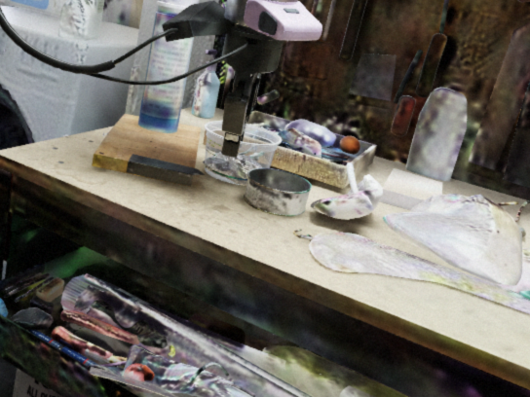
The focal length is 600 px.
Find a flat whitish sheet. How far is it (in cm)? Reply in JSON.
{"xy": [322, 247], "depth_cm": 68.3}
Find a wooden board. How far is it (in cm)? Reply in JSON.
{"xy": [114, 153], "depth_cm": 82.4}
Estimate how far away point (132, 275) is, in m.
0.971
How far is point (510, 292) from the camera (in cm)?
66.7
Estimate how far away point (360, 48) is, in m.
1.152
